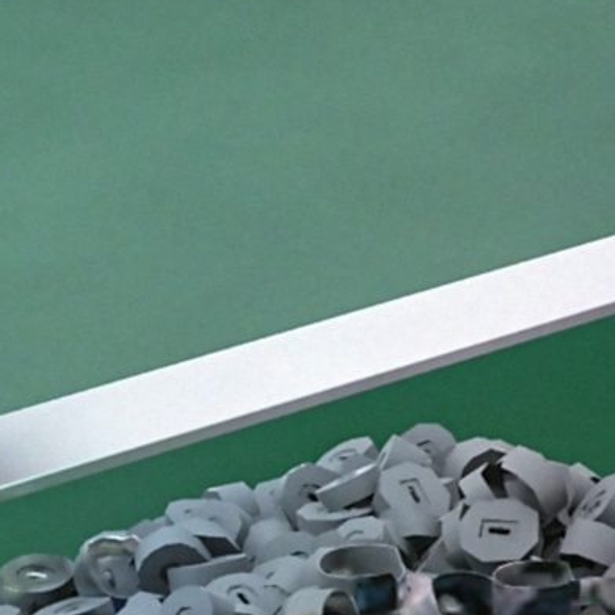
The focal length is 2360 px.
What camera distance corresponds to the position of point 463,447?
0.867 meters

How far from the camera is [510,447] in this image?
889mm

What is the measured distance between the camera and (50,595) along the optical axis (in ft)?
2.720

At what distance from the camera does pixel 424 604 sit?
29.07 inches

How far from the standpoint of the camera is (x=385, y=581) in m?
0.730

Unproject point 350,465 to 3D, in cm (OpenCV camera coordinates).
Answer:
(1.6, 6.0, 89.1)

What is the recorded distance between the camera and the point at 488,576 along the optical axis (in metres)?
0.767

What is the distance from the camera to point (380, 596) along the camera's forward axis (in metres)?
0.731

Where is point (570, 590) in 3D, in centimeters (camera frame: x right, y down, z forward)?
(8.3, 9.0, 74.6)

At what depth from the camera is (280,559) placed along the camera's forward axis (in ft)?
2.687

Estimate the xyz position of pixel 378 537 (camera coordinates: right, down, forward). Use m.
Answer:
(0.024, 0.078, 0.799)

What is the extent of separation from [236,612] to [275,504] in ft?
0.428

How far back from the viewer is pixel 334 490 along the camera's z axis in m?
0.847
